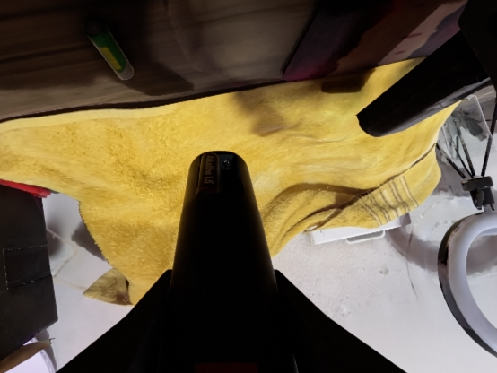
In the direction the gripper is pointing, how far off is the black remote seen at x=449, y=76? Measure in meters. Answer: about 0.078 meters
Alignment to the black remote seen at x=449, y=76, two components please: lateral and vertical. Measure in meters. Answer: 0.117 meters to the right, then 0.065 meters up
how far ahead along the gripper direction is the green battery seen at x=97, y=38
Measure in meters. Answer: about 0.073 meters
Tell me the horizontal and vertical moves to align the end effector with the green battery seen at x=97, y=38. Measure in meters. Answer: 0.059 meters to the left, then 0.083 meters up
